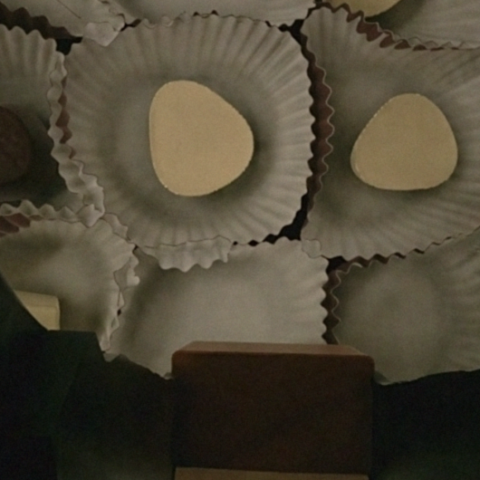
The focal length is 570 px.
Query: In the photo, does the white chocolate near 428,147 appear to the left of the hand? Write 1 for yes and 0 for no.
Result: 0
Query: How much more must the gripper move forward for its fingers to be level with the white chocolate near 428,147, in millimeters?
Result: 87
